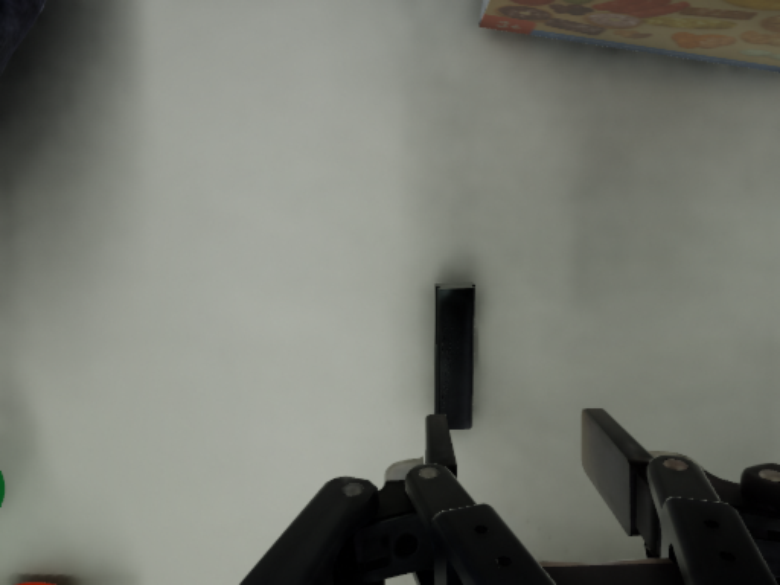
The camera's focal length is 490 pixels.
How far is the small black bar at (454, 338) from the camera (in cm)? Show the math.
Physical span: about 7.0 cm
Edge pixels: (454, 282), (454, 429)
Apparent span = 429 - 282 = 147 px
Distance = focal length * physical span / apparent span = 490 * 7.0 / 147 = 23.3 cm
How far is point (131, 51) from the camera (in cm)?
22.2
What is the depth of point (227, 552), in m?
0.26
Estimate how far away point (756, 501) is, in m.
0.11
